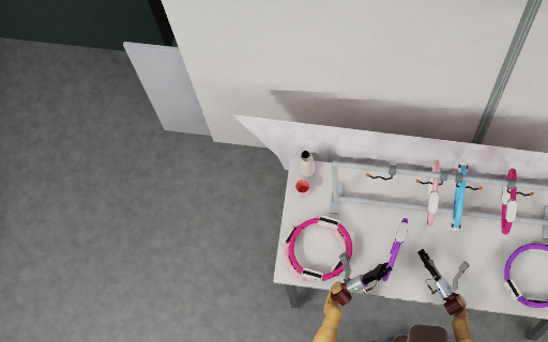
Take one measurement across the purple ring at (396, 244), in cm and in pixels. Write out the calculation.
Real size: about 22.8 cm
Opposite edges: (387, 267), (407, 218)
Size in the image = sqrt((407 - 387)^2 + (267 - 218)^2) = 53 px
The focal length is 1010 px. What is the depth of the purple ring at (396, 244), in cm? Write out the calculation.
Distance from the camera = focal length * real size / size in the image = 1010 * 22.8 / 53 = 434.5 cm
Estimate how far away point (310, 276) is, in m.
4.392
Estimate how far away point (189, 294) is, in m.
5.216
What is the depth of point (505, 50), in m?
3.924
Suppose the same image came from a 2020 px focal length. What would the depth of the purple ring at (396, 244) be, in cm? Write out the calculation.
Distance from the camera = focal length * real size / size in the image = 2020 * 22.8 / 53 = 869.0 cm
